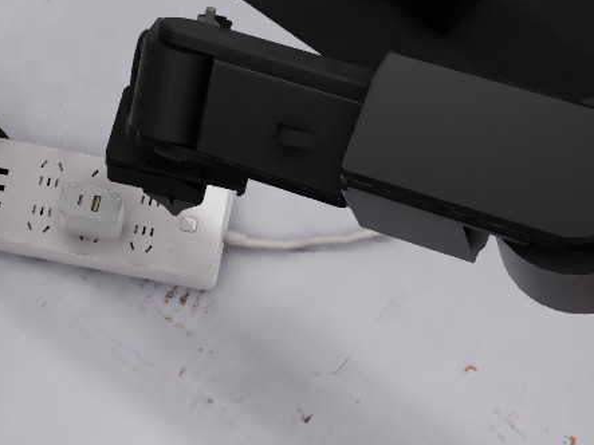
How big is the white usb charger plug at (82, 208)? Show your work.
Physical span ~ 5.3 cm
Edges: (59, 203), (123, 219)
Span in the image = sqrt((123 - 59)**2 + (219 - 203)**2) = 66 px
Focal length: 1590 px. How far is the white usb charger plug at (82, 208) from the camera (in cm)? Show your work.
Distance = focal length * physical span / span in the image = 1590 * 5.3 / 66 = 127.7 cm
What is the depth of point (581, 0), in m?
1.849
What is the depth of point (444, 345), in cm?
126.4
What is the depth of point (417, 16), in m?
1.842
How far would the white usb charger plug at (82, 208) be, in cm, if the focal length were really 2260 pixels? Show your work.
Distance = focal length * physical span / span in the image = 2260 * 5.3 / 66 = 181.5 cm
